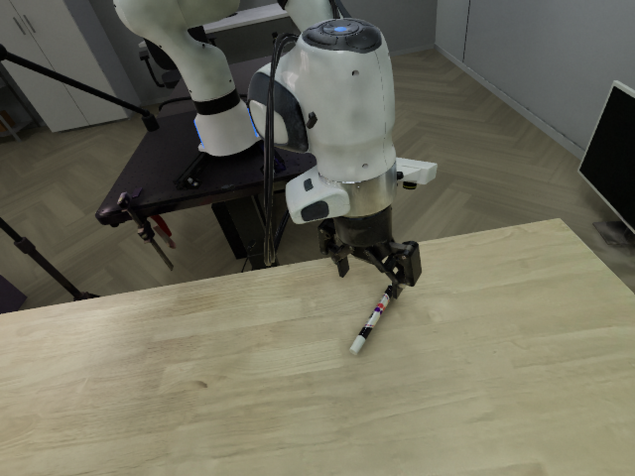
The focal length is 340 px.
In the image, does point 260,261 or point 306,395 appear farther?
point 260,261

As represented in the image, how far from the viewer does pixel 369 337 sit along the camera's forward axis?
0.551 m

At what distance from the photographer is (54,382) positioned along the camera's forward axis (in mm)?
589

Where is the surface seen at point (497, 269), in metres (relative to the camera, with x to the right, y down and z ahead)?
(0.325, 0.056, 0.608)

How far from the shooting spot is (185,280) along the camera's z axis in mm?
1732

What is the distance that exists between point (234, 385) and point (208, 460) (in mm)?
103

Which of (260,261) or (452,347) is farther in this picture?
(260,261)

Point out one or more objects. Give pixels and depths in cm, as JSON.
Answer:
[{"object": "black tripod stand", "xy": [21, 242], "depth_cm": 95.3}]

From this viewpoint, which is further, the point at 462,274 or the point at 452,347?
the point at 462,274

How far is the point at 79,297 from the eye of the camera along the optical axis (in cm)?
112.7

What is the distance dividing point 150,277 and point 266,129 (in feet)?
5.782

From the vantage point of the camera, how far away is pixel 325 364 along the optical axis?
529 mm

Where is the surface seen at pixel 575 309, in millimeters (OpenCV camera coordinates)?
(404, 112, 527)

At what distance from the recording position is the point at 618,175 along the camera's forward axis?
135.5 centimetres

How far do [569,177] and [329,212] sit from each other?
1999 mm

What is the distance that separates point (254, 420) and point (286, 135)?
0.397 m

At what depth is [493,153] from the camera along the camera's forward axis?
2110 mm

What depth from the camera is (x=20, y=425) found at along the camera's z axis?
53.9cm
